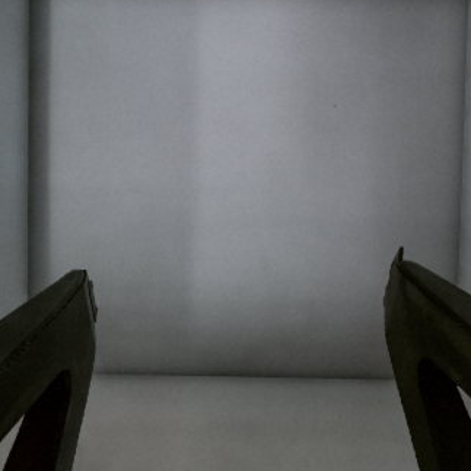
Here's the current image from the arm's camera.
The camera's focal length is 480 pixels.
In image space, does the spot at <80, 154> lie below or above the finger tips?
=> The spot at <80, 154> appears above the finger tips in the 2D image.
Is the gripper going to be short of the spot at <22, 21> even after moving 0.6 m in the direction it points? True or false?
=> False.
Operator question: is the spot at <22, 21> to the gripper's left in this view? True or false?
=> True.
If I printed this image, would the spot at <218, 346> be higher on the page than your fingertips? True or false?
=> False.
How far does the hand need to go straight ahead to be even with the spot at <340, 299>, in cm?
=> About 19.3 cm.
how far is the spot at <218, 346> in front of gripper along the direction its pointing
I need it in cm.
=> About 17.4 cm.
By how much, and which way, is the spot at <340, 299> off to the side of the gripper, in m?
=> Maybe 0.081 m to the right.
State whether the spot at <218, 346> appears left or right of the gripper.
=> Pretty sure it's left.
